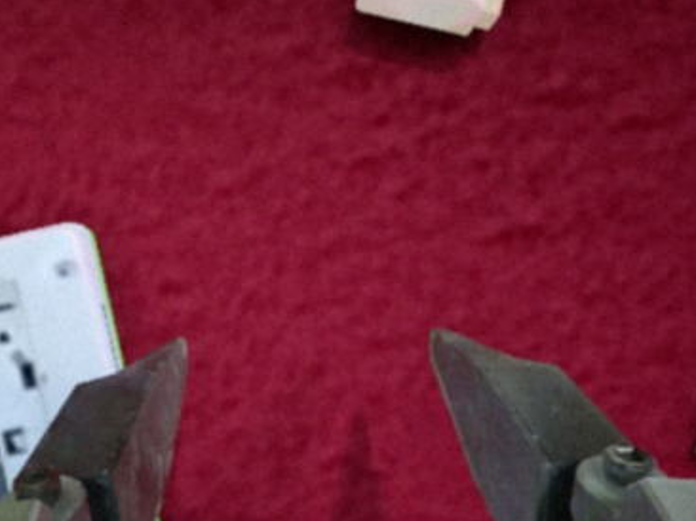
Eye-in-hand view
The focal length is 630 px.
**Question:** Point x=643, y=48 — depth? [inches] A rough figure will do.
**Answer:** 8in

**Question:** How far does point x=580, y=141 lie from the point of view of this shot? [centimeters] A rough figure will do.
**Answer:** 20cm

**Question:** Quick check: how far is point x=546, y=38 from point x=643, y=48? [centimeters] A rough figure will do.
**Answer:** 3cm

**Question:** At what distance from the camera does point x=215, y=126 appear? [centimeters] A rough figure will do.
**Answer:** 19cm

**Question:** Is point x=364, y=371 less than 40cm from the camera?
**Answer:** yes

